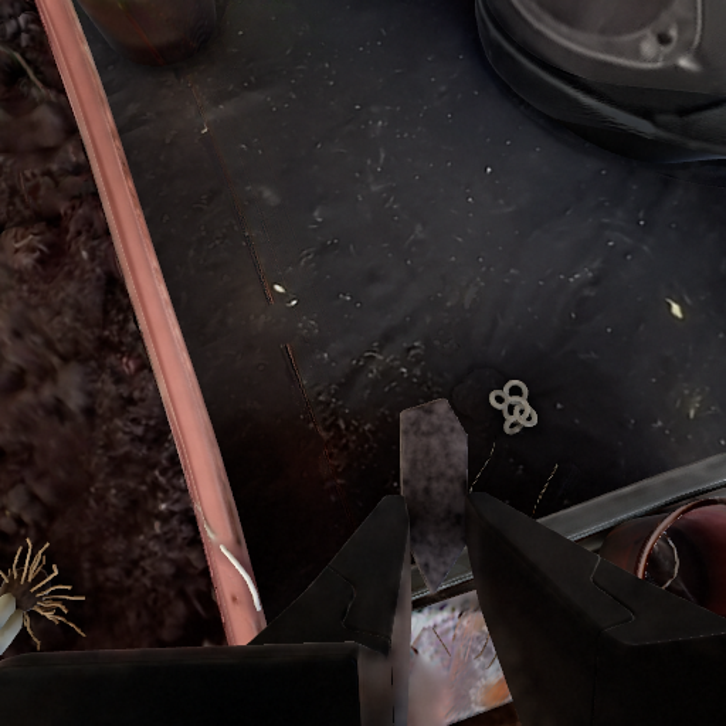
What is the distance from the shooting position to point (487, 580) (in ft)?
0.29

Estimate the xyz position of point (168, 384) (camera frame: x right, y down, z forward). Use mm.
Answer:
(-78, 9, 207)

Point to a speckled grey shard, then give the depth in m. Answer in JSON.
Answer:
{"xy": [431, 438], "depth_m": 0.109}

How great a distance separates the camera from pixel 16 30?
0.29 metres

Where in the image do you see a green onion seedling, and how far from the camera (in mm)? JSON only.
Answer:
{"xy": [21, 584], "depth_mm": 227}

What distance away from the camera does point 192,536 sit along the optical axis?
25.1 cm

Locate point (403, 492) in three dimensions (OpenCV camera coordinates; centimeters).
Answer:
(0.8, 2.7, 10.8)

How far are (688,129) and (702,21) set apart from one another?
3.29 inches

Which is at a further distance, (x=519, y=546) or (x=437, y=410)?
(x=437, y=410)

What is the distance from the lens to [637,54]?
300 mm

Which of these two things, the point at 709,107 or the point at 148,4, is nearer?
the point at 709,107

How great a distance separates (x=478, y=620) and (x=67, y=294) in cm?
30.0

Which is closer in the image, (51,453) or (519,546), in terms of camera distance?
(519,546)

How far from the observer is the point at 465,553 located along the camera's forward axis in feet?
0.82

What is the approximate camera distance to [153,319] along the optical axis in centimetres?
21.1

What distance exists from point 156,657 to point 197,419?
6.98 inches

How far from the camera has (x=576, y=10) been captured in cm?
30.4

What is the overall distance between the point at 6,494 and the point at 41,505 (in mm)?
17

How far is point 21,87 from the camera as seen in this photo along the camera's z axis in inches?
11.33
